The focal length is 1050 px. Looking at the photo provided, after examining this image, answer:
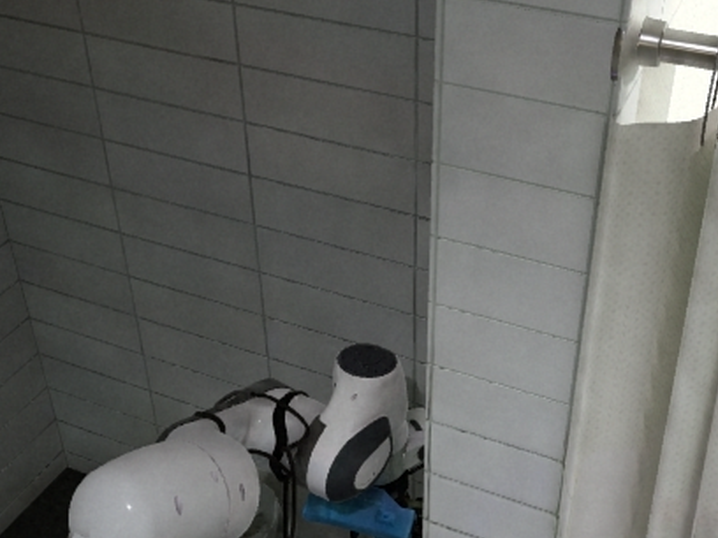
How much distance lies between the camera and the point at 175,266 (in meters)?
1.475

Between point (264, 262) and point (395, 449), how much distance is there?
31.7 cm

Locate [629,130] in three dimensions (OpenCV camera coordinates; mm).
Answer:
(201, -103, 769)

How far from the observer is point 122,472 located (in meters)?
0.870

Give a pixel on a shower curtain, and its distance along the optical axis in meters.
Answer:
[680,220], 0.822 meters

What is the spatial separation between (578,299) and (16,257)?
103.0 centimetres

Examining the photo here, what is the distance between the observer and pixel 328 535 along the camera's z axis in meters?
1.650

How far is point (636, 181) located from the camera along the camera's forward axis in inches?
31.31

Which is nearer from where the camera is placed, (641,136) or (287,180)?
(641,136)

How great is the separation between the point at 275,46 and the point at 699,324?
0.604 m

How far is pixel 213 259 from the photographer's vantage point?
1.433 m

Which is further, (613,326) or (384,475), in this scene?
(384,475)

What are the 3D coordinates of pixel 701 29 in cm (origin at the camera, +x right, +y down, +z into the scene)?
(39.6, -27.8, 119.3)

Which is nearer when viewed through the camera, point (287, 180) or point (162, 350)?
point (287, 180)

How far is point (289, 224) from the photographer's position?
133.2cm

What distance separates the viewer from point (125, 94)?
1344 mm

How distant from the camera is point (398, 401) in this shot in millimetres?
1195

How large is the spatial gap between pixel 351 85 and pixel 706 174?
18.56 inches
